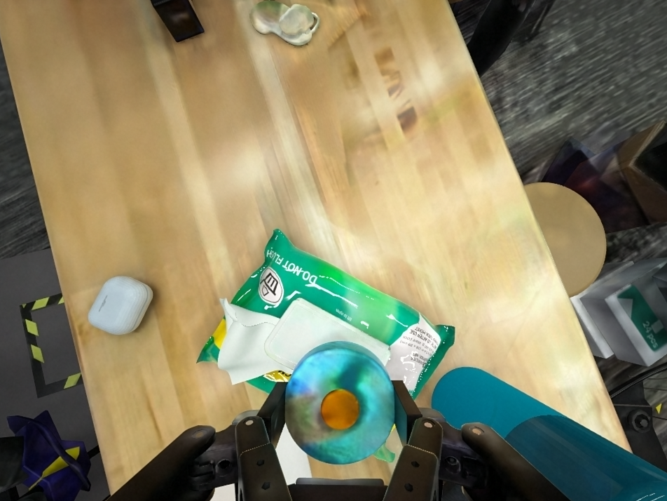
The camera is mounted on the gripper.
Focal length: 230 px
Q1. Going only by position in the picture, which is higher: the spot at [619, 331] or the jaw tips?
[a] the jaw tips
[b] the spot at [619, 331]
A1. b

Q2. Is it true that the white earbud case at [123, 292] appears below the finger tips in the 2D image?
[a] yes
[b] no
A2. b

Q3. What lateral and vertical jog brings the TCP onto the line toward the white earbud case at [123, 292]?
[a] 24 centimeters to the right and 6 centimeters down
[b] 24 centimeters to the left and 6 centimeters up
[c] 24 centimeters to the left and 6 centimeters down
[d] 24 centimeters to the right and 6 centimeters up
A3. b

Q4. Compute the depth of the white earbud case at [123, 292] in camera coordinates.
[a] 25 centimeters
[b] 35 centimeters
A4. a

